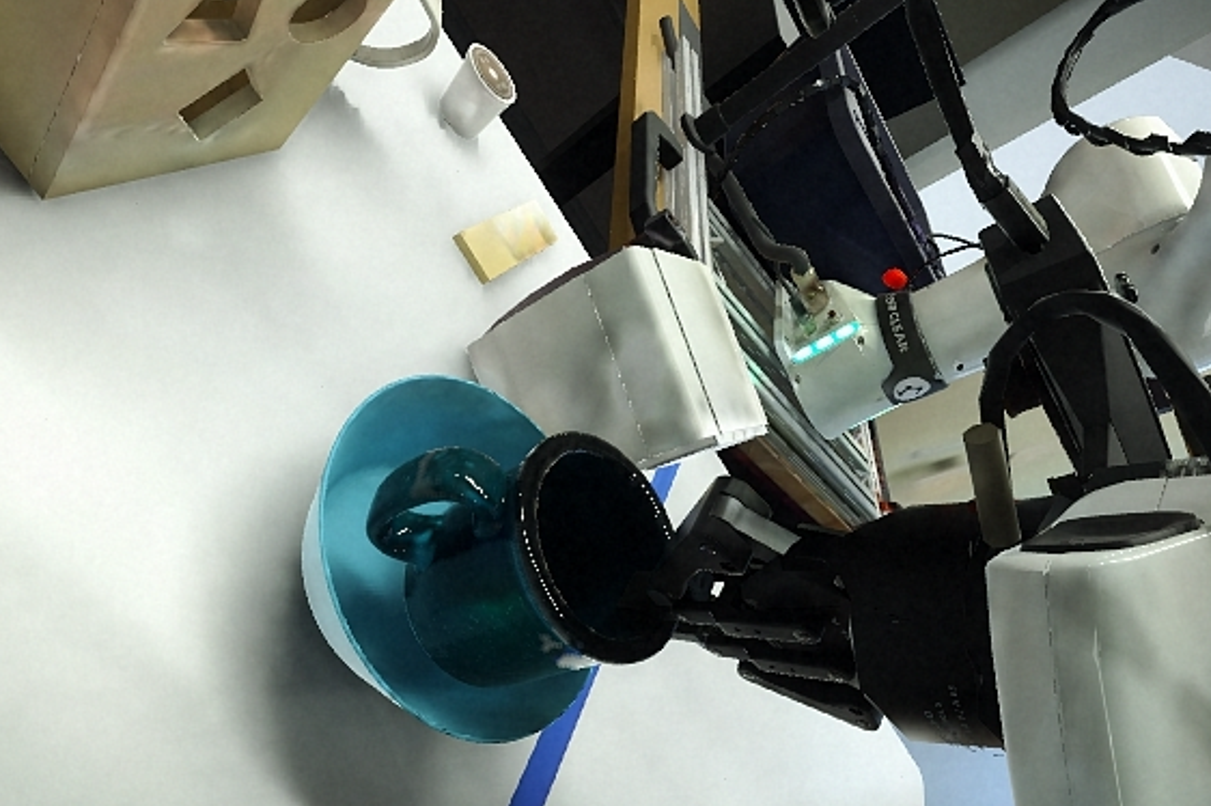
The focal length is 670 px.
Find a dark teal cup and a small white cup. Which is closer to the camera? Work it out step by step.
Dark teal cup: pixel (481, 565), depth ≈ 27.5 cm
Small white cup: pixel (488, 89), depth ≈ 49.2 cm
Compare the depths: 27.5 < 49.2
Closer to the camera: dark teal cup
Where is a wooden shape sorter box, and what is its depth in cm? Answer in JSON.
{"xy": [76, 80], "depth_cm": 23.9}
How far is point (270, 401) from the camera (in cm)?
33.0
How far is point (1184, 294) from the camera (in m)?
0.580
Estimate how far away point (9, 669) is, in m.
0.225
